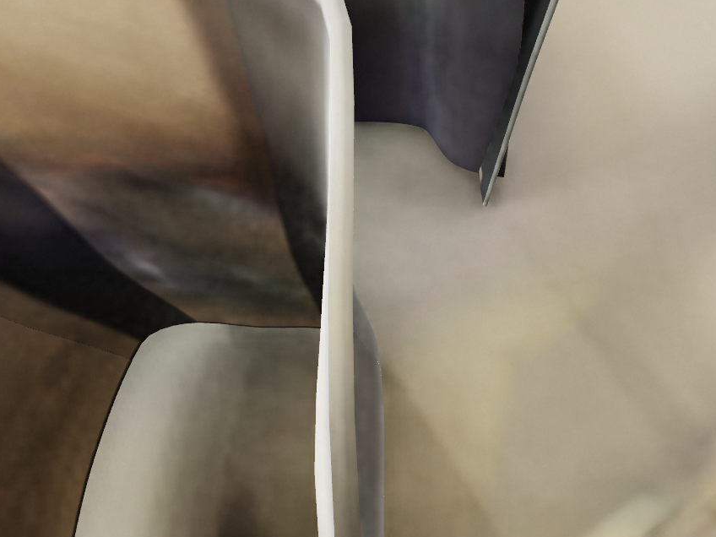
(1) How far back from the lens is pixel <103, 112>?
Solution: approximately 126 mm
(2) How far away from the viewer does pixel <664, 531> sit?
Solution: approximately 272 mm
(3) Would pixel <88, 52> be farther from the viewpoint than pixel <461, 137>?
Solution: no
